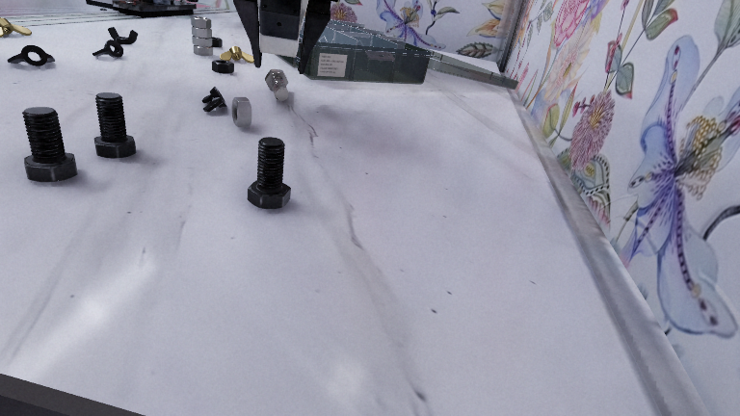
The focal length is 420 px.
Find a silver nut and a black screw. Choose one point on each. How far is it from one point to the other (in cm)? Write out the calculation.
Silver nut: pixel (240, 113), depth ≈ 36.2 cm
Black screw: pixel (117, 145), depth ≈ 28.1 cm
Gap in the image plane ≈ 6.9 cm
Depth gap = 36.2 - 28.1 = 8.1 cm
Distance = √(gap in the image plane² + depth gap²) = √(6.9² + 8.1²) = 10.6 cm
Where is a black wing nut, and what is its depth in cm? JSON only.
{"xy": [35, 48], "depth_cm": 43.3}
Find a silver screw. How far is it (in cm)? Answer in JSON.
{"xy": [275, 75], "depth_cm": 48.6}
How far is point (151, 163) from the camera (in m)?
0.29
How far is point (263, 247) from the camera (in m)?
0.22
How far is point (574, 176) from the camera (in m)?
0.45
